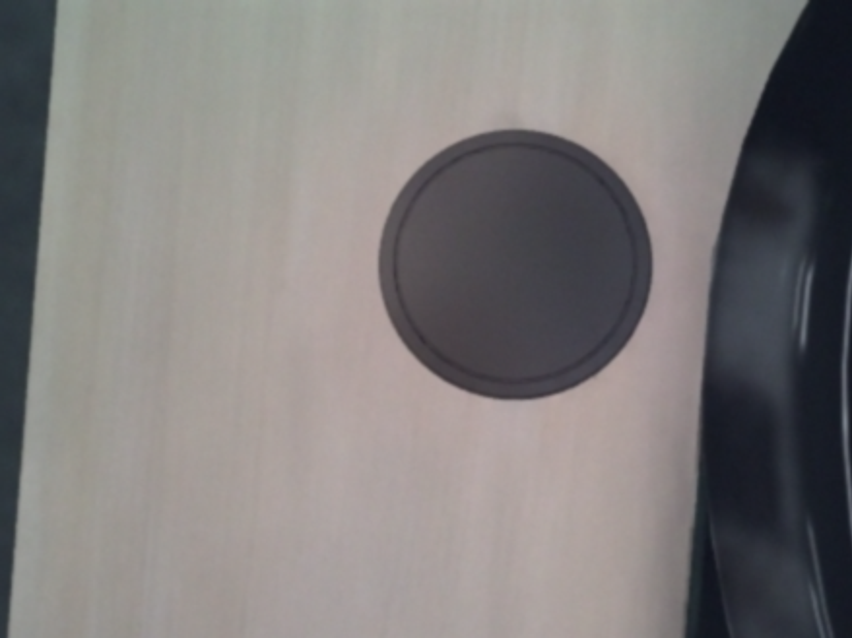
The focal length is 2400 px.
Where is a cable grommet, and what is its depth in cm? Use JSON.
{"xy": [554, 241], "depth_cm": 43.5}
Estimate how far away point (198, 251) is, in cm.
43.7
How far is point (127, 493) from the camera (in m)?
0.432
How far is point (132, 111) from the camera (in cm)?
44.0
